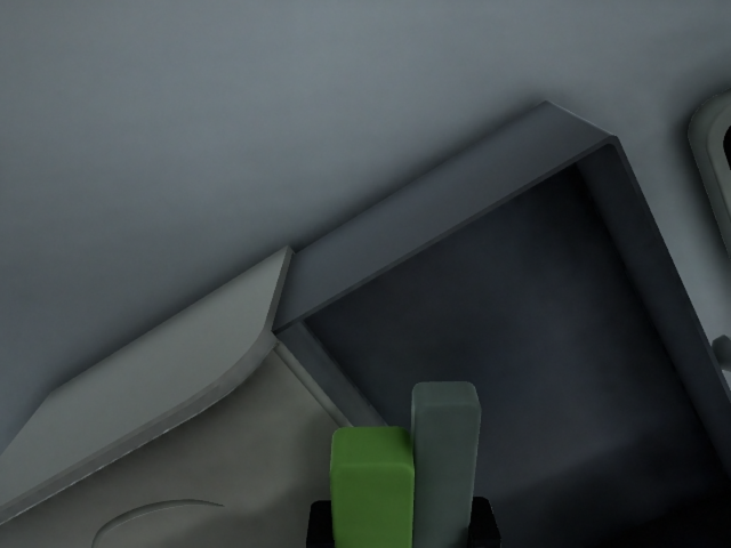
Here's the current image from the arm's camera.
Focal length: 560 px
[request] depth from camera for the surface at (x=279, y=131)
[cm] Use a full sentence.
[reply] From where the picture was taken, the surface at (x=279, y=131) is about 20.8 centimeters away.
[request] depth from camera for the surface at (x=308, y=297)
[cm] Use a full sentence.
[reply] From where the picture was taken, the surface at (x=308, y=297) is about 18.0 centimeters away.
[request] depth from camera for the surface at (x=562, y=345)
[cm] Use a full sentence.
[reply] From where the picture was taken, the surface at (x=562, y=345) is about 24.5 centimeters away.
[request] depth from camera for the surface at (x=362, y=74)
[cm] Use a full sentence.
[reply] From where the picture was taken, the surface at (x=362, y=74) is about 20.0 centimeters away.
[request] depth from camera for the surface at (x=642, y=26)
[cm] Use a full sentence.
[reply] From where the picture was taken, the surface at (x=642, y=26) is about 19.3 centimeters away.
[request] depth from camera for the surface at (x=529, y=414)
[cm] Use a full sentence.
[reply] From where the picture was taken, the surface at (x=529, y=414) is about 26.2 centimeters away.
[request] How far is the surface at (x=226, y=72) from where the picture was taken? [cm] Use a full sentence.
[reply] In this image, the depth of the surface at (x=226, y=72) is roughly 19.9 centimeters.
